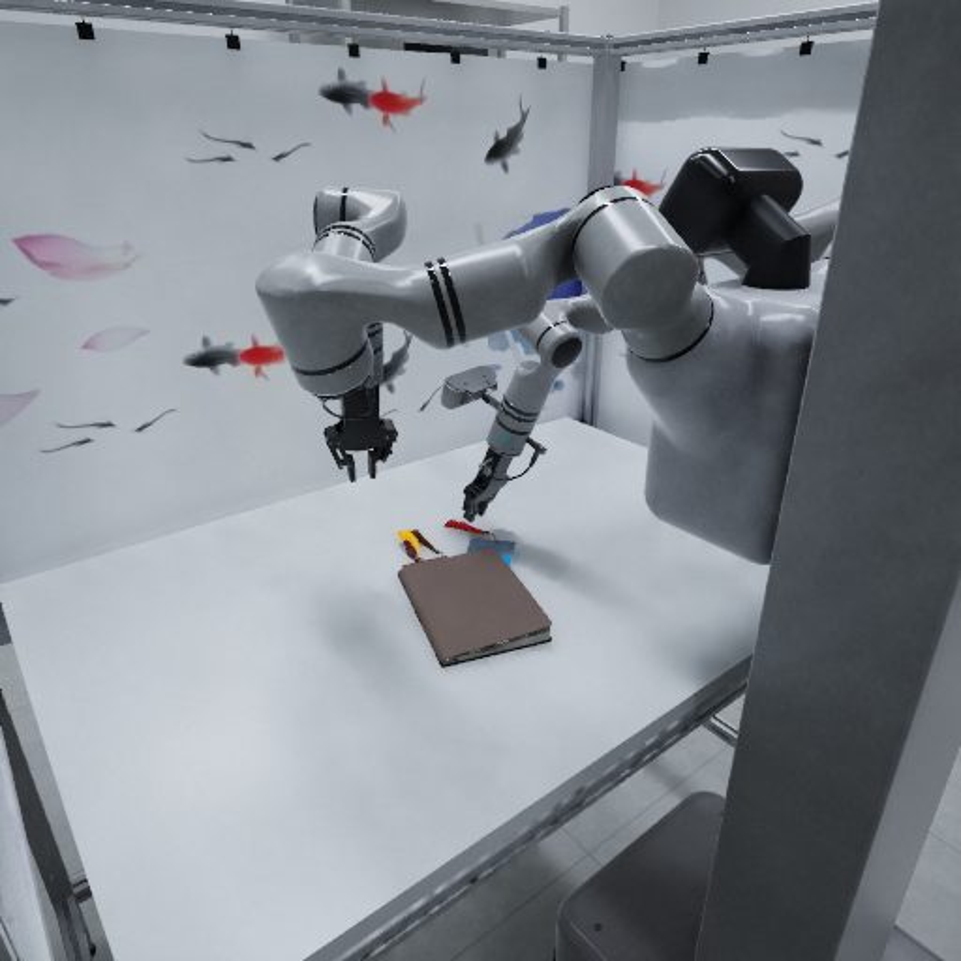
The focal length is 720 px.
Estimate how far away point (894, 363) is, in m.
0.564
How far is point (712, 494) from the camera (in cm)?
74.4
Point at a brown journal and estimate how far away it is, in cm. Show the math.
Location: (488, 601)
Edges: (418, 619), (528, 591)
Size in the image = √((528 - 418)² + (619 - 591)²) = 114 px
Real size ≈ 15.1 cm
Depth = focal length · real size / size in the image = 720 · 15.1 / 114 = 95.4 cm
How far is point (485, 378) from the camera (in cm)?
105.0
